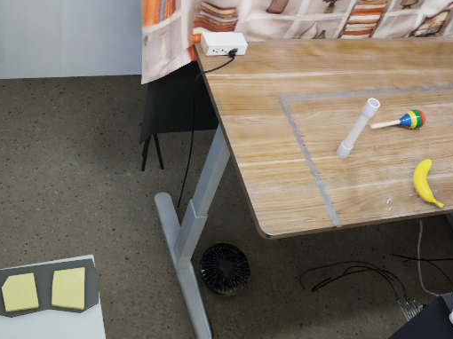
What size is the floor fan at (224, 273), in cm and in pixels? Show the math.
True size ≈ 21.0 cm
Edges: (224, 243), (224, 296)
Size in the image = 296 − 243 = 53 px
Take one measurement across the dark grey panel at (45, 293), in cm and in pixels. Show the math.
True size ≈ 14.9 cm
Edges: (42, 264), (48, 309)
Size in the image = √((48 − 42)² + (309 − 264)²) = 45 px
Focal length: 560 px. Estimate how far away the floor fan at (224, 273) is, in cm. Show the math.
Depth = focal length × true size / size in the image = 560 × 21.0 / 53 = 221.9 cm
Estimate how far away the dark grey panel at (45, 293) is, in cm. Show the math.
Depth = focal length × true size / size in the image = 560 × 14.9 / 45 = 185.4 cm
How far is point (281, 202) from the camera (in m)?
1.502
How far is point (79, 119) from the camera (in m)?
2.650
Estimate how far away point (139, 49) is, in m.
2.804
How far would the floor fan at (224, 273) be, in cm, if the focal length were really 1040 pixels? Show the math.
Depth = focal length × true size / size in the image = 1040 × 21.0 / 53 = 412.1 cm
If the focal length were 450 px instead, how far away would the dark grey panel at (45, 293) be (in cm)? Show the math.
Depth = focal length × true size / size in the image = 450 × 14.9 / 45 = 149.0 cm
